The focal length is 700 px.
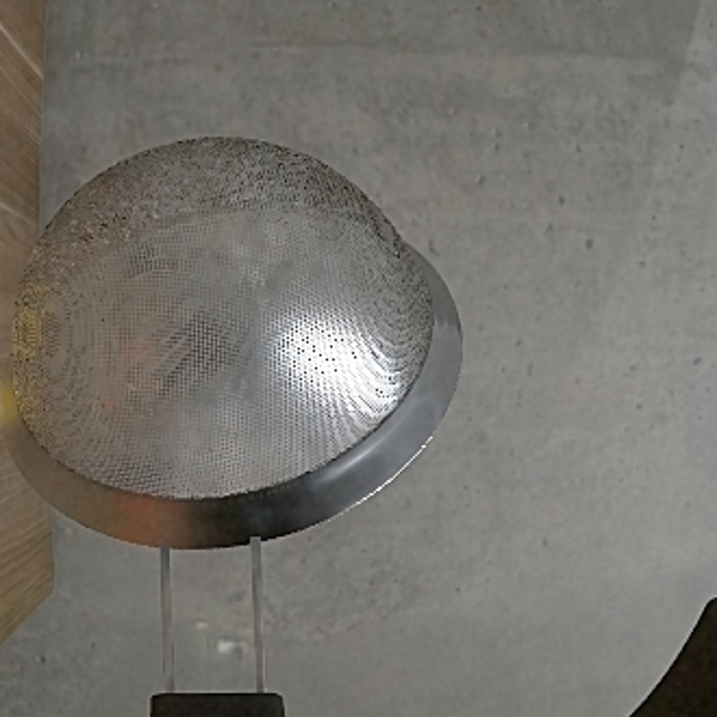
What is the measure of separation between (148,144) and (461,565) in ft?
1.83

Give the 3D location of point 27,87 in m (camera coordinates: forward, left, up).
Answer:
(0.614, 0.330, 0.276)

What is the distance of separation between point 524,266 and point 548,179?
10.4 cm

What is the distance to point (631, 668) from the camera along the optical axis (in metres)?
0.76

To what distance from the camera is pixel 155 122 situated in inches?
27.01

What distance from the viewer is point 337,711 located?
70.9 centimetres

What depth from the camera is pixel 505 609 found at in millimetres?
734

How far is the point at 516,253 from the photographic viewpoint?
0.74m

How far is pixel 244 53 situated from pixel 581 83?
1.281 ft

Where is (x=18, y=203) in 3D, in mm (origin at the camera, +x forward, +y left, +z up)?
(601, 323, 149)

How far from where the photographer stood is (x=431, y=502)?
723mm

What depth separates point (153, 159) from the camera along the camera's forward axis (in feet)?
0.53

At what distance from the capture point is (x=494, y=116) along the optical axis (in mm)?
736

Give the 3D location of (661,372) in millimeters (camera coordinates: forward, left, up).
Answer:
(761, -352, -19)

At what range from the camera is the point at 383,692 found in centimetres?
71.6
